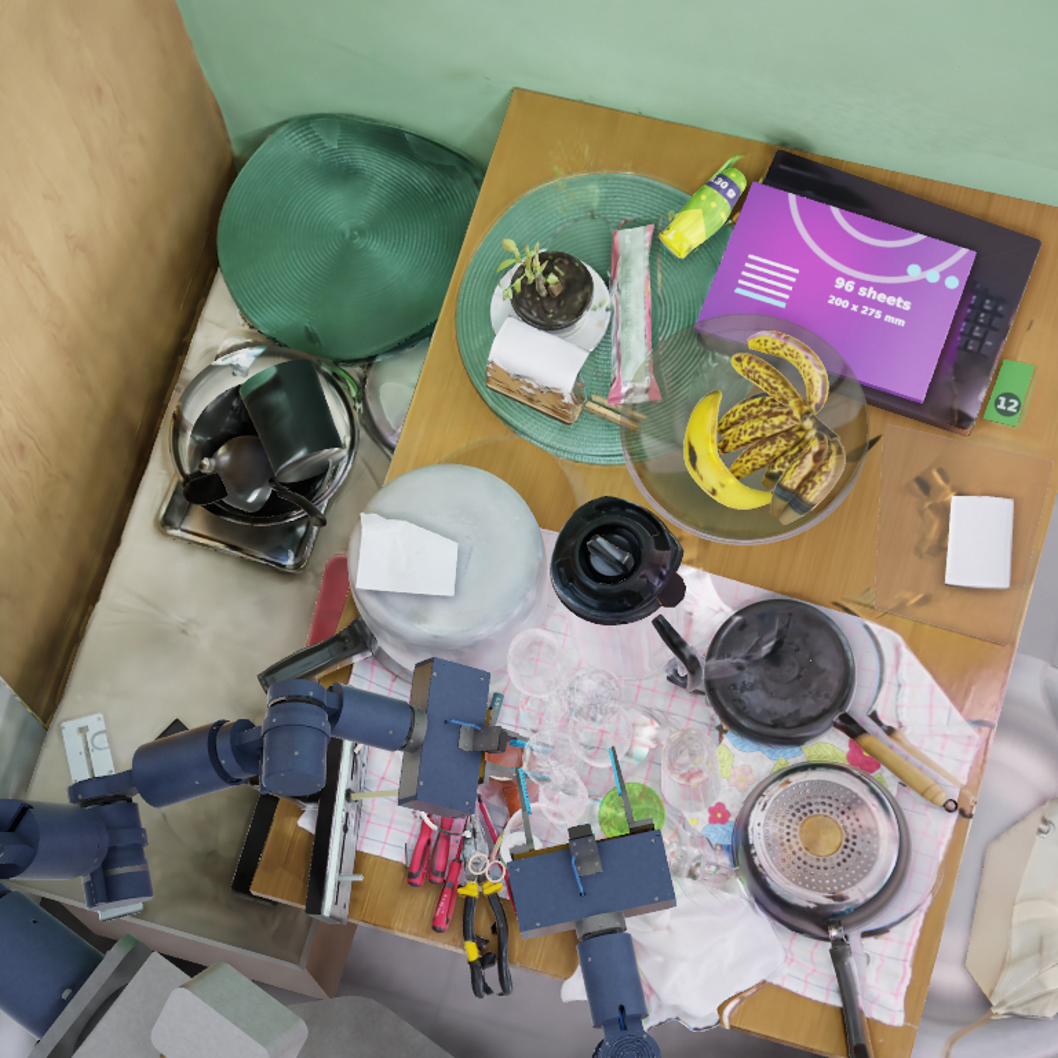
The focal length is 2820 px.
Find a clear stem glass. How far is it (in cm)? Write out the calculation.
Location: (544, 758)
Opposite edges: (530, 777), (579, 772)
Size in the image = √((579 - 530)² + (777 - 772)²) = 49 px
Real size ≈ 5.4 cm
Depth = focal length × real size / size in the image = 2820 × 5.4 / 49 = 310.8 cm
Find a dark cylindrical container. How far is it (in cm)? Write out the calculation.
Location: (287, 394)
Opposite edges: (272, 366), (313, 476)
Size in the image = √((313 - 272)² + (476 - 366)²) = 117 px
Real size ≈ 15.6 cm
Depth = focal length × real size / size in the image = 2820 × 15.6 / 117 = 376.0 cm
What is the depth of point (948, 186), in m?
3.50
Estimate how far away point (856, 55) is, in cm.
327.3
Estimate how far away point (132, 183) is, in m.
3.66
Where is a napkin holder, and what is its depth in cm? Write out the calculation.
Location: (531, 375)
Opposite edges: (492, 347), (586, 392)
Size in the image = √((586 - 492)² + (392 - 347)²) = 104 px
Real size ≈ 12.8 cm
Depth = focal length × real size / size in the image = 2820 × 12.8 / 104 = 347.1 cm
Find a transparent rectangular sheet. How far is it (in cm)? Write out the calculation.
Location: (909, 509)
Opposite edges: (926, 622), (969, 442)
Size in the image = √((969 - 926)² + (622 - 442)²) = 185 px
Real size ≈ 23.1 cm
Depth = focal length × real size / size in the image = 2820 × 23.1 / 185 = 352.1 cm
